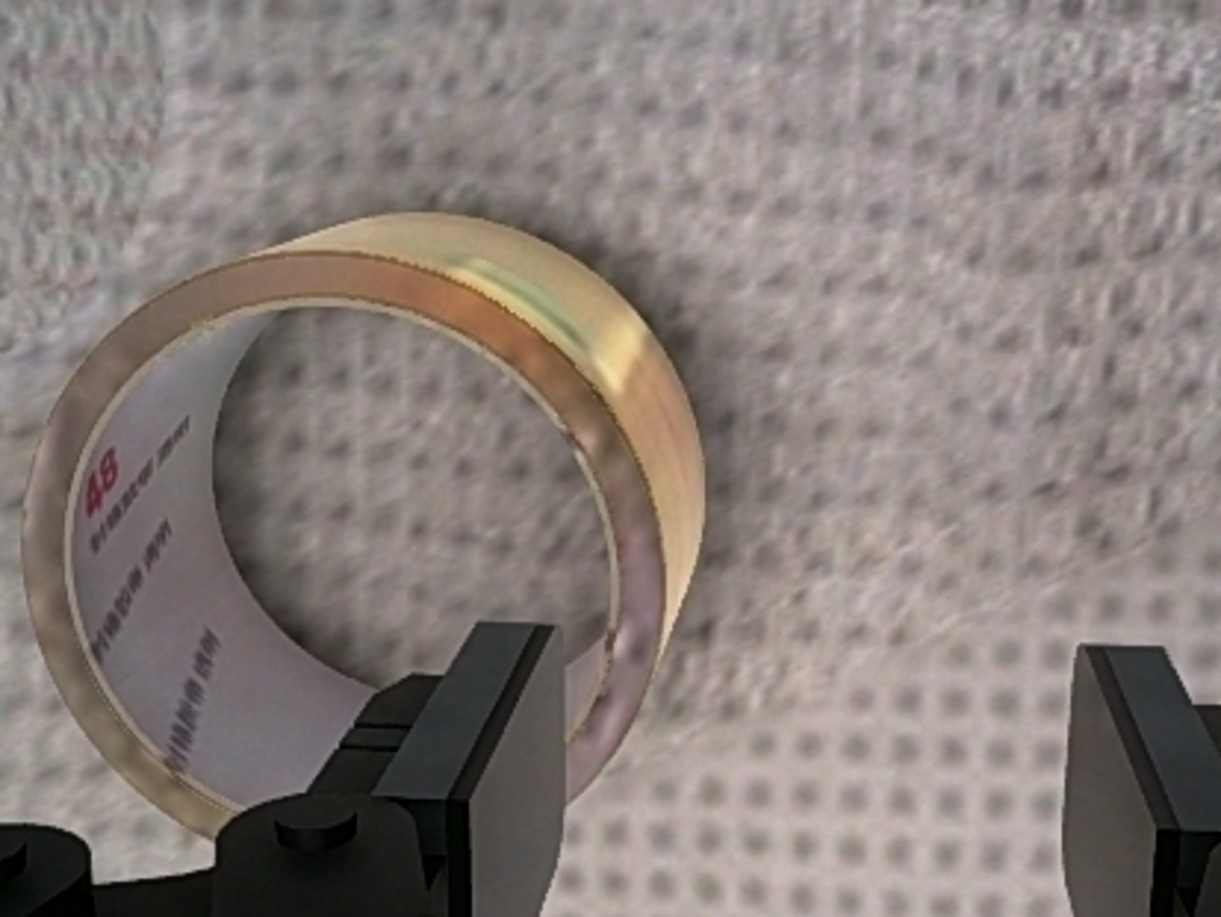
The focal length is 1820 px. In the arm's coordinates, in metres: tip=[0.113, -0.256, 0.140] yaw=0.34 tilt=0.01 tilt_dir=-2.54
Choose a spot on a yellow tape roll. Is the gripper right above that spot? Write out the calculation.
Yellow tape roll: at (107, 443)
Spot straight below the gripper: (834, 393)
Offset right in the picture ≈ -0.097 m
Offset up in the picture ≈ 0.001 m
Picture right, in the arm's axes = (cos(yaw), sin(yaw)) = (cos(0.34), sin(0.34)) = (0.943, 0.333)
Picture up, in the arm's axes = (-sin(yaw), cos(yaw)) = (-0.333, 0.943)
Move = offset right * picture right + offset up * picture up = -0.097 * (0.943, 0.333) + 0.001 * (-0.333, 0.943) = (-0.092, -0.031) m
Target = tip + move = (0.113, -0.256) + (-0.092, -0.031) = (0.021, -0.287) m
Distance to move = sqrt((-0.092)^2 + (-0.031)^2) = 0.097 m
Lined up (within 0.02 m)? 0.097 >= 0.02, so no
